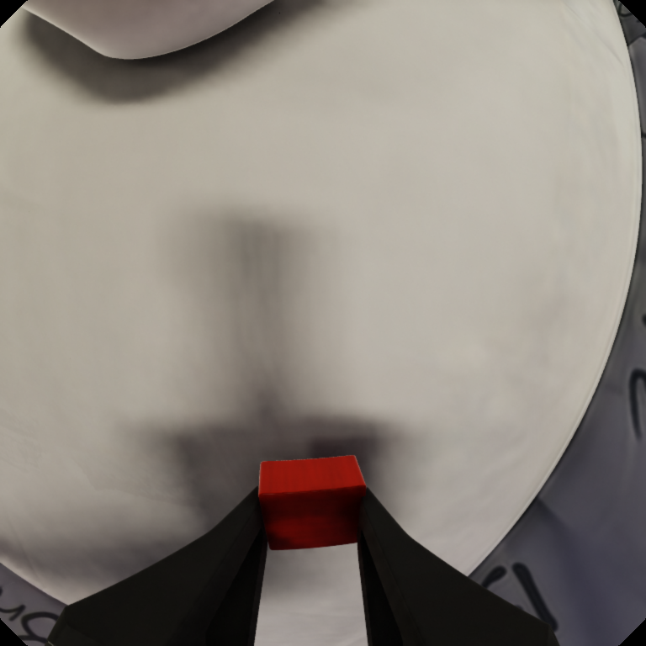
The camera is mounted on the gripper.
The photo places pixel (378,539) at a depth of 55 millimetres.
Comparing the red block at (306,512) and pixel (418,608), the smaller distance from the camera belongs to pixel (418,608).
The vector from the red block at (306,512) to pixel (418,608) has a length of 53 millimetres.
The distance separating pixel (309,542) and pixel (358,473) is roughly 32 millimetres.
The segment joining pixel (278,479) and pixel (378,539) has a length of 36 millimetres.
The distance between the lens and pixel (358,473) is 83 millimetres.
